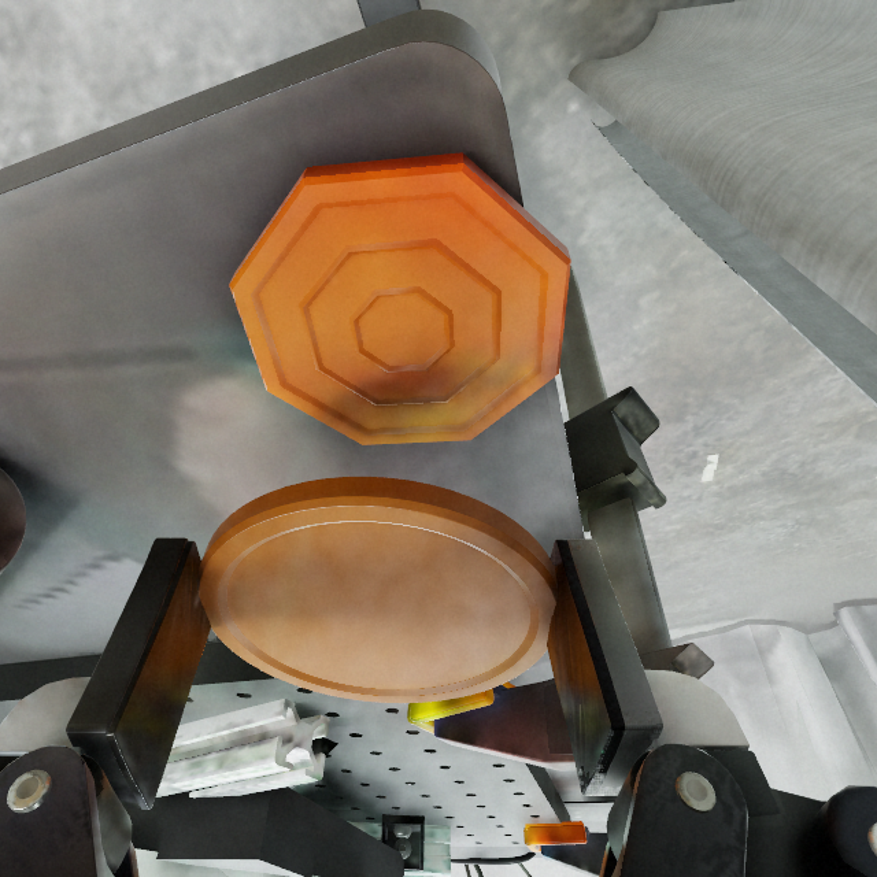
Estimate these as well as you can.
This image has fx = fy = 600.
Question: Find the true width of the eight sided orange lid at (466, 326). (Unit: centimeters)
Answer: Maybe 6.2 cm.

Question: Estimate the camera's range to the round orange lid at (443, 626). (Unit: centimeters)
Answer: The depth is 11.4 cm.

